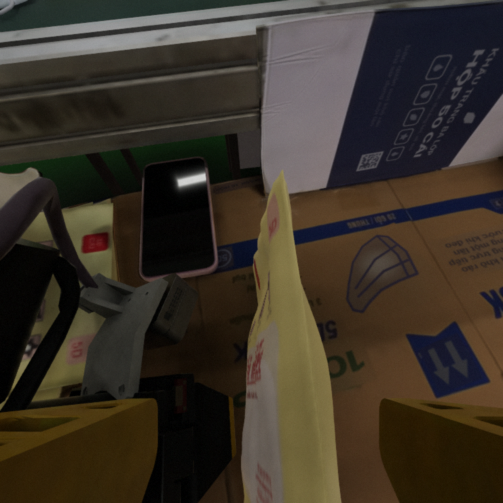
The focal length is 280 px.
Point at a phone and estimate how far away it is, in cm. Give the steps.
Position in the image: (166, 194)
Opposite edges: (140, 222), (213, 214)
Apparent size = √((213 - 140)² + (222 - 214)²) = 73 px
Real size ≈ 8.0 cm
Depth = focal length × real size / apparent size = 280 × 8.0 / 73 = 30.7 cm
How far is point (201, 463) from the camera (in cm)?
16.2
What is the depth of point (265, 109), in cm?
24.1
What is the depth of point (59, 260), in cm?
11.4
